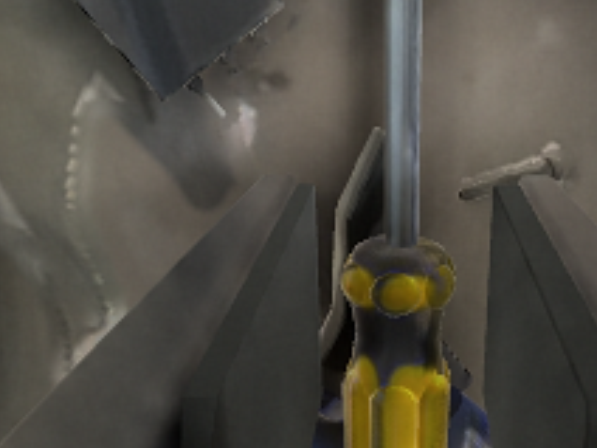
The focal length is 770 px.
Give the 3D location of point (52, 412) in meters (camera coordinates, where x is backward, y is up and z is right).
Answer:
(-0.041, -0.010, -0.013)

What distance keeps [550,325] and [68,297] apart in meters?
0.076

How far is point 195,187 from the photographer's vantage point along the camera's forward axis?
0.112m

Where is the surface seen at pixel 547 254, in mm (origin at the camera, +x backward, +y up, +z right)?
(-64, -3, 21)

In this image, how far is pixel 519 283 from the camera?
0.067m

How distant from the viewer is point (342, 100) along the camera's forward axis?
0.377 feet

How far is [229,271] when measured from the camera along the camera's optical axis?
61mm

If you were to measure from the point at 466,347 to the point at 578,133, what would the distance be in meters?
0.042

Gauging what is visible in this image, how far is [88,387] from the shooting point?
1.73 inches

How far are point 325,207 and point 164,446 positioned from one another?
79 millimetres

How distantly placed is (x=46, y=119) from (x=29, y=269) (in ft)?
0.066

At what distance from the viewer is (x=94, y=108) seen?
105 mm

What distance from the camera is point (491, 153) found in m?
0.125

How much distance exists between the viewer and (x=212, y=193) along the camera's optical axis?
113mm

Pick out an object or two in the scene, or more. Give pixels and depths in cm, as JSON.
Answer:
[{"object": "yellow screwdriver", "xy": [409, 280], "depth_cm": 10.3}]
